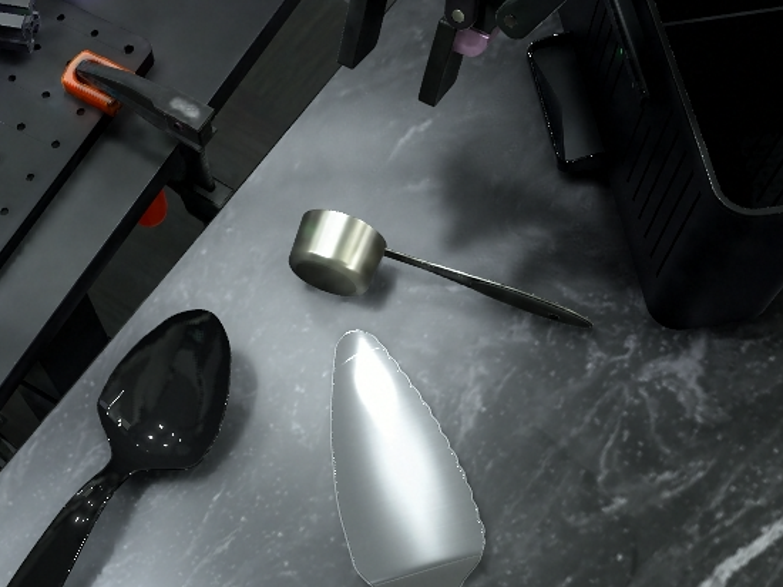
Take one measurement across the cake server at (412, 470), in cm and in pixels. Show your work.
True span ≈ 5.6 cm
Edge pixels: (336, 493), (457, 458)
Apparent span = √((457 - 336)² + (493 - 458)²) = 126 px
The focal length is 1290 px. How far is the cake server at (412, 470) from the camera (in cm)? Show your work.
Distance = focal length · true span / apparent span = 1290 · 5.6 / 126 = 57.3 cm
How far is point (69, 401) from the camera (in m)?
0.60
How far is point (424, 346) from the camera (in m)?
0.60
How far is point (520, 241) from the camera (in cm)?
62.2
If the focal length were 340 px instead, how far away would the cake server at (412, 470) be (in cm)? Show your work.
Distance = focal length · true span / apparent span = 340 · 5.6 / 126 = 15.1 cm
